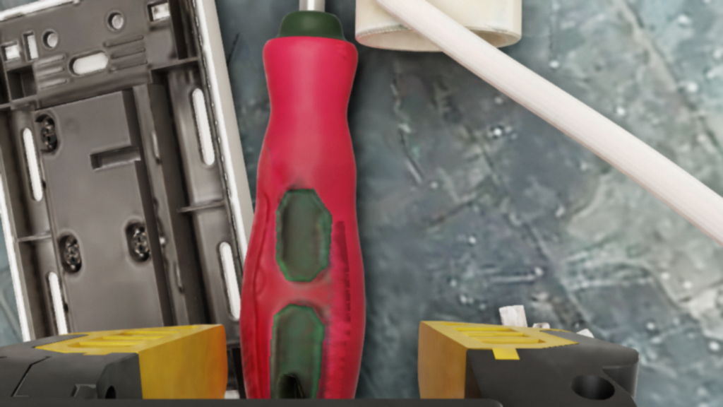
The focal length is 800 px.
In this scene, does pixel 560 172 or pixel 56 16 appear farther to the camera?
pixel 56 16

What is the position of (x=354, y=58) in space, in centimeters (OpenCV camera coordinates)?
(-0.2, -3.3, 18.2)

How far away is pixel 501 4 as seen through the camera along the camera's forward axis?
156 millimetres

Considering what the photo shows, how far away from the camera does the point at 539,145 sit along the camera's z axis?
7.18 inches

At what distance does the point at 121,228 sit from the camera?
7.80 inches

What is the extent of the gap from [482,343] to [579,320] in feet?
0.211

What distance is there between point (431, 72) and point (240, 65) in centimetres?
5.0

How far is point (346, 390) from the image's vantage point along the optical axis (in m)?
0.179

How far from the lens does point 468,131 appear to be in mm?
187

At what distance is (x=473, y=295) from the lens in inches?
7.45

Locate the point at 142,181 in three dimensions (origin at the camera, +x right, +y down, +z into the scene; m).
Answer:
(-0.054, -0.005, 0.198)

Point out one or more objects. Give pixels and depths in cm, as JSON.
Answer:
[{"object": "long white cable", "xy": [644, 159], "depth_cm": 12.2}]

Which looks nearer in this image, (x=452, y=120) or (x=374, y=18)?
(x=374, y=18)

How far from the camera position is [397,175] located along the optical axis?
19.3 centimetres

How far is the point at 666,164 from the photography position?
0.121m

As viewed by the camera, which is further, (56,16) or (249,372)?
(56,16)
